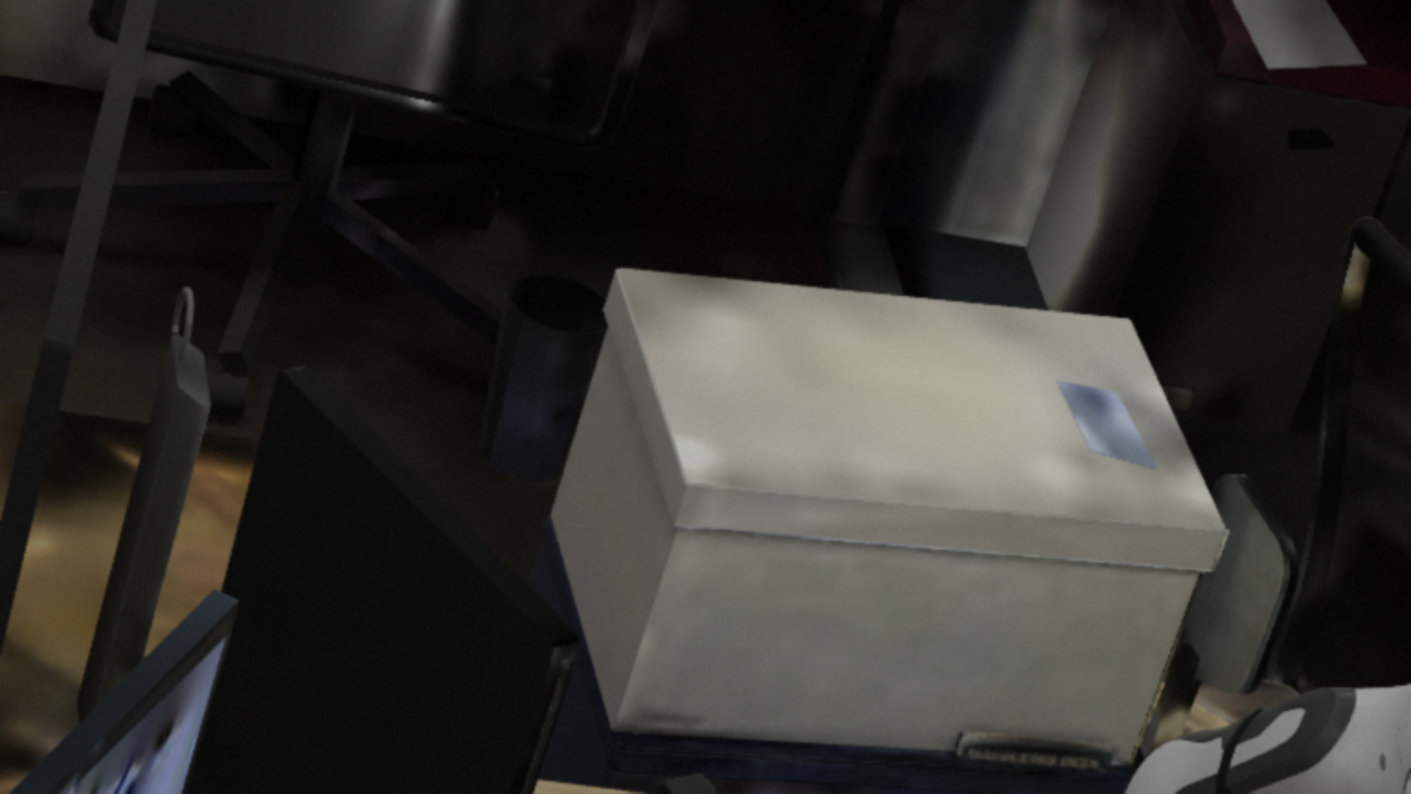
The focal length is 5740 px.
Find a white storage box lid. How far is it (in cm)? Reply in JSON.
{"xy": [846, 419], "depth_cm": 457.8}
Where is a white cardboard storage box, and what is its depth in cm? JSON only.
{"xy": [1051, 675], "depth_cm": 464.5}
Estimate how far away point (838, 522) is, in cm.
448.8
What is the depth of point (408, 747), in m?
3.877
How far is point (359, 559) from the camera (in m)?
3.888
